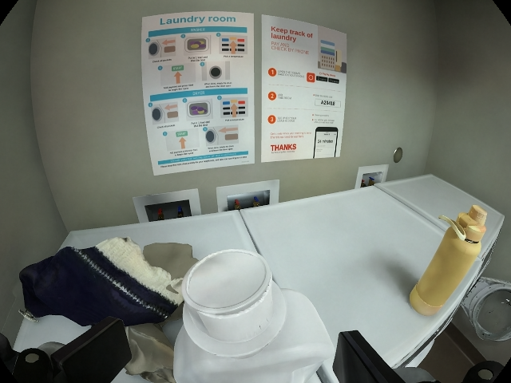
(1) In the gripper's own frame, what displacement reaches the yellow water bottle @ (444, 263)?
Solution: 0.372 m to the right; 0.059 m down; 0.198 m forward
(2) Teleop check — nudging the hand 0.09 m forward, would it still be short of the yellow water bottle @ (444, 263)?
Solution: Yep
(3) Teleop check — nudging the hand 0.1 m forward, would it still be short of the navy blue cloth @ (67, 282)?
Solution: Yep
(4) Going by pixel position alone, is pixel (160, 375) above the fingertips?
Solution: Nope
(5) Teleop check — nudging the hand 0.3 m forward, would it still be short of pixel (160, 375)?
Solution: Nope
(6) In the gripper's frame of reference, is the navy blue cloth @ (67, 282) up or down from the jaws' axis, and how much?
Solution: 0.098 m down
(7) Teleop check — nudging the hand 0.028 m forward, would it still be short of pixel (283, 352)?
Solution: Yep
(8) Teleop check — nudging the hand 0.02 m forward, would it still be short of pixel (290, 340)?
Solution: Yep
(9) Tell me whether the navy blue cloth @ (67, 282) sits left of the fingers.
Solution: Yep
